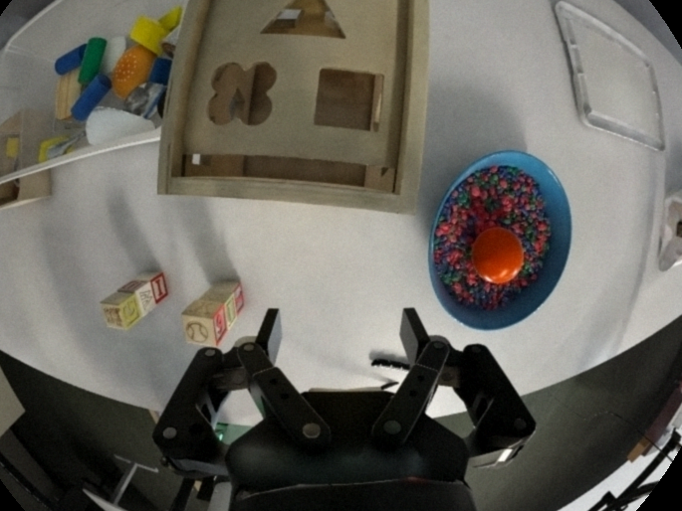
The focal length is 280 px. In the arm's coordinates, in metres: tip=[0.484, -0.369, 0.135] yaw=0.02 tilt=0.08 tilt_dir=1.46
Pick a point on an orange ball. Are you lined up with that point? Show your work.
Orange ball: pixel (499, 255)
Where the gripper would land: (335, 262)
Offset right in the picture ≈ 0.138 m
Offset up in the picture ≈ 0.028 m
Picture right, in the arm's axes = (cos(yaw), sin(yaw)) = (cos(0.02), sin(0.02)) = (1.000, 0.020)
Picture up, in the arm's axes = (-sin(yaw), cos(yaw)) = (-0.020, 1.000)
Move = offset right × picture right + offset up × picture up = 0.138 × (1.000, 0.020) + 0.028 × (-0.020, 1.000) = (0.137, 0.031) m
Goal = tip + move = (0.484, -0.369) + (0.137, 0.031) = (0.621, -0.338) m
Length of the move = √(0.137² + 0.031²) = 0.140 m
Lined up (within 0.02 m)? 0.140 ≥ 0.02, so no
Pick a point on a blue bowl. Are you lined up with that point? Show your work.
Blue bowl: pixel (521, 312)
Where the gripper would land: (335, 262)
Offset right in the picture ≈ 0.198 m
Offset up in the picture ≈ -0.041 m
Picture right, in the arm's axes = (cos(yaw), sin(yaw)) = (cos(0.02), sin(0.02)) = (1.000, 0.020)
Picture up, in the arm's axes = (-sin(yaw), cos(yaw)) = (-0.020, 1.000)
Move = offset right × picture right + offset up × picture up = 0.198 × (1.000, 0.020) + (-0.041) × (-0.020, 1.000) = (0.199, -0.037) m
Goal = tip + move = (0.484, -0.369) + (0.199, -0.037) = (0.683, -0.406) m
Length of the move = √(0.199² + (-0.037)²) = 0.202 m
Lined up (within 0.02 m)? 0.202 ≥ 0.02, so no
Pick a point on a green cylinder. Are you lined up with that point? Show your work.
Green cylinder: pixel (94, 61)
Where the gripper would land: (335, 262)
Offset right in the picture ≈ -0.298 m
Offset up in the picture ≈ 0.261 m
Picture right, in the arm's axes = (cos(yaw), sin(yaw)) = (cos(0.02), sin(0.02)) = (1.000, 0.020)
Picture up, in the arm's axes = (-sin(yaw), cos(yaw)) = (-0.020, 1.000)
Move = offset right × picture right + offset up × picture up = -0.298 × (1.000, 0.020) + 0.261 × (-0.020, 1.000) = (-0.303, 0.255) m
Goal = tip + move = (0.484, -0.369) + (-0.303, 0.255) = (0.181, -0.114) m
Length of the move = √((-0.303)² + 0.255²) = 0.396 m
Lined up (within 0.02 m)? 0.396 ≥ 0.02, so no
